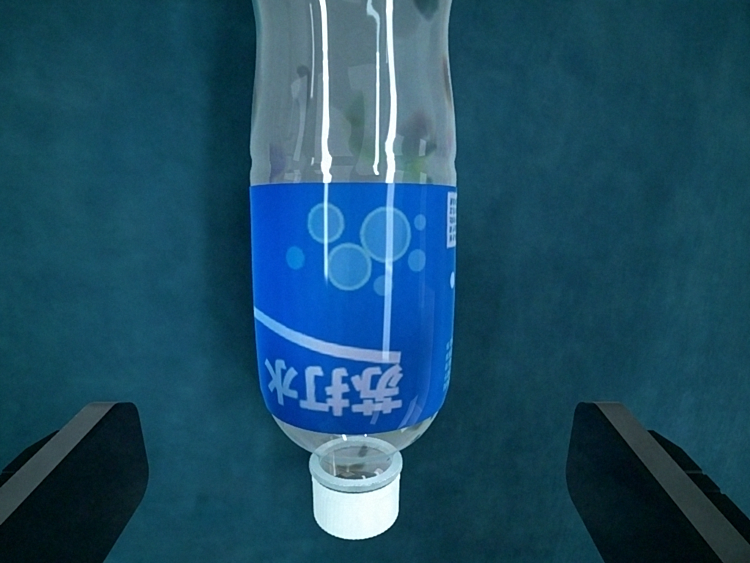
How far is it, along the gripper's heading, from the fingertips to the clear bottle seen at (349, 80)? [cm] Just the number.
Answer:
3.8
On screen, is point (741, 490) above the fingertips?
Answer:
No
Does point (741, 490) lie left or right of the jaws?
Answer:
right
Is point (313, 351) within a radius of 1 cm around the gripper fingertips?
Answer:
No
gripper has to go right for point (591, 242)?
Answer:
Yes
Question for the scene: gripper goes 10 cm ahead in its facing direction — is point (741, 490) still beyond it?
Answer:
Yes
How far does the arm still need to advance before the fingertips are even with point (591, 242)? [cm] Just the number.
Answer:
14.3
